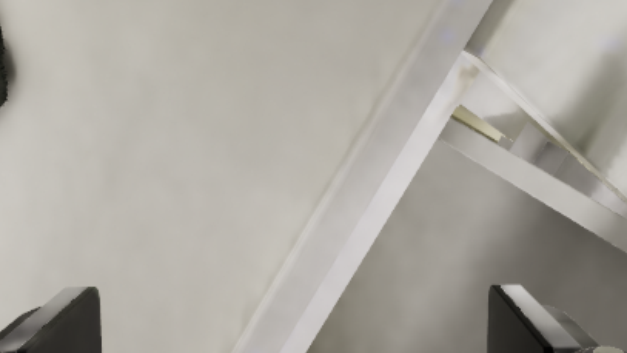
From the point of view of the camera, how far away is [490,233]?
430 mm

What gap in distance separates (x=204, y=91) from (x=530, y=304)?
0.214 m

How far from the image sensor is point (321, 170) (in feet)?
0.907

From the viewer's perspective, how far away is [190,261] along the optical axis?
1.000ft

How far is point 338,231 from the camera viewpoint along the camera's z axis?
29.5cm

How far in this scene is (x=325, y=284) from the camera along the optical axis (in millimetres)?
362

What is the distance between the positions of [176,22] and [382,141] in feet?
0.398

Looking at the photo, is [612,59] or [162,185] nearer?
[162,185]

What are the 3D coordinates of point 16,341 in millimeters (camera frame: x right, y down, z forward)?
(-50, 28, 118)

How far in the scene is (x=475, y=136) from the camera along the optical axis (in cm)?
37.6

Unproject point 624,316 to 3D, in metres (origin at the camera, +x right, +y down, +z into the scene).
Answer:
(0.174, 0.078, 0.383)

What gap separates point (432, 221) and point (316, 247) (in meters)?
0.181

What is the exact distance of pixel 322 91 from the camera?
28.2 centimetres

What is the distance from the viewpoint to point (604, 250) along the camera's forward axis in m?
0.394

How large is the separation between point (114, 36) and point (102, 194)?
3.19 inches

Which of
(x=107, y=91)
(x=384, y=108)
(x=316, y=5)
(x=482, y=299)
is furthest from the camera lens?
(x=482, y=299)

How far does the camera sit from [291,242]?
10.96 inches

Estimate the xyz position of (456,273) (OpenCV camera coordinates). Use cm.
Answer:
(9.1, 6.2, 43.8)

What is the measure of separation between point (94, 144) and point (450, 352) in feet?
0.809

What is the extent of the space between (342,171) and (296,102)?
0.123 feet

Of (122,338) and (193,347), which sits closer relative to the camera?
(193,347)

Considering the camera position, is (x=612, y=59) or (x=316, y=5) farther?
(x=612, y=59)

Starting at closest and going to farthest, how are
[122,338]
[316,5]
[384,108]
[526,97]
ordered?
[384,108] < [316,5] < [122,338] < [526,97]
